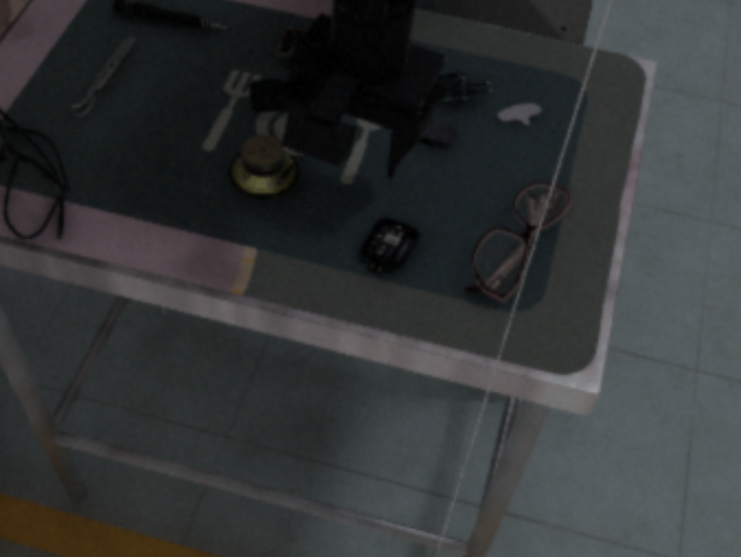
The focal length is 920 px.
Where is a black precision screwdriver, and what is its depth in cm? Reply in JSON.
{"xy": [169, 16], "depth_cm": 87.2}
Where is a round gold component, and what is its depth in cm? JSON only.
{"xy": [261, 178], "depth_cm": 76.2}
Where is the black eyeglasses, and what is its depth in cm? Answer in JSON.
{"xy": [31, 207], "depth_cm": 72.2}
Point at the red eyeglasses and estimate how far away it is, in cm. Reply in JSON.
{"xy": [489, 262], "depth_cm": 72.0}
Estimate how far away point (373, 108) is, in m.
0.667
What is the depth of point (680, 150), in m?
1.685
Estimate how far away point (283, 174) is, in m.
0.767
